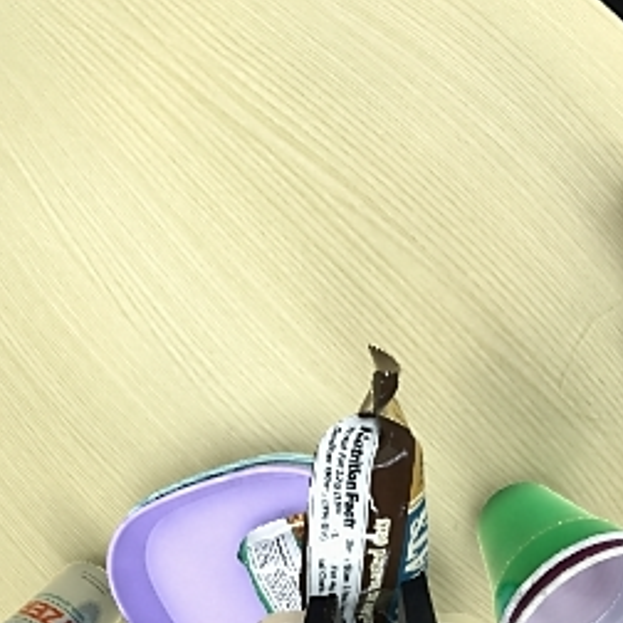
<question>Estimate the camera's range to the seltzer can at pixel (70, 606). [cm] No need to be exact. Spell it out.</question>
<answer>Twenty-four centimetres</answer>
<question>Kindly provide the distance between the surface at (456, 609) and the green cup at pixel (512, 537). [cm] No need to be exact. Spell it out.</question>
<answer>Twelve centimetres</answer>
<question>What's the depth of the green cup at pixel (512, 537) in this frame? [cm] No need to be exact. Spell it out.</question>
<answer>Twenty centimetres</answer>
<question>Tell me the distance between the seltzer can at pixel (70, 606) and the surface at (614, 260). [cm] No need to be exact. Spell it out.</question>
<answer>Forty-two centimetres</answer>
